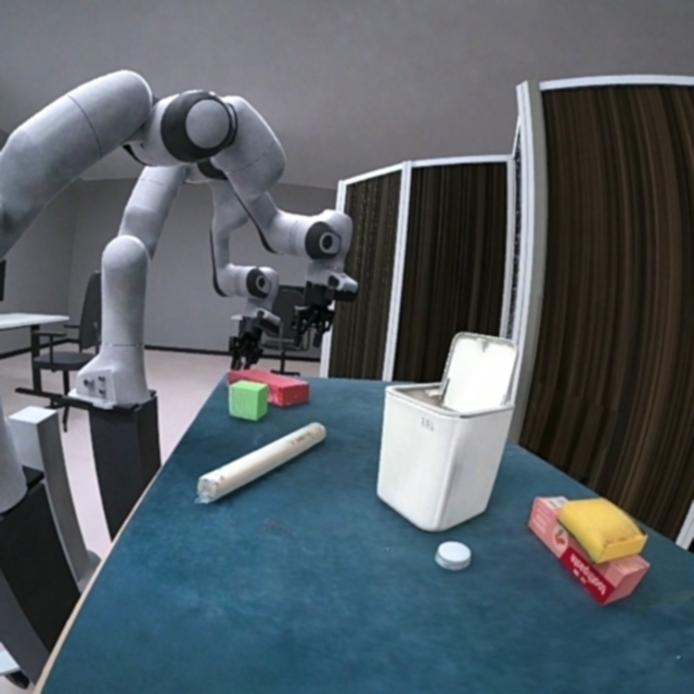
The yellow sponge @ (x=598, y=527) appears at a camera distance of 267 millimetres.
The camera depth at the bottle cap @ (x=445, y=552) is 335 millimetres.
Of the pair the green cube @ (x=246, y=397) and the pink toothpaste box @ (x=611, y=581), the one farther out is the green cube.
Looking through the camera, the long white cylinder @ (x=283, y=448) is about 545 millimetres away.
Relative to the spot at (x=50, y=119), the spot at (x=451, y=405) is further back by 267 millimetres.
Between the spot at (x=563, y=415) and the spot at (x=570, y=401), the distance is 44 millimetres.
The depth of the spot at (x=447, y=242) is 1542 millimetres.
Measured from the camera, the spot at (x=545, y=192) is 804 millimetres away.
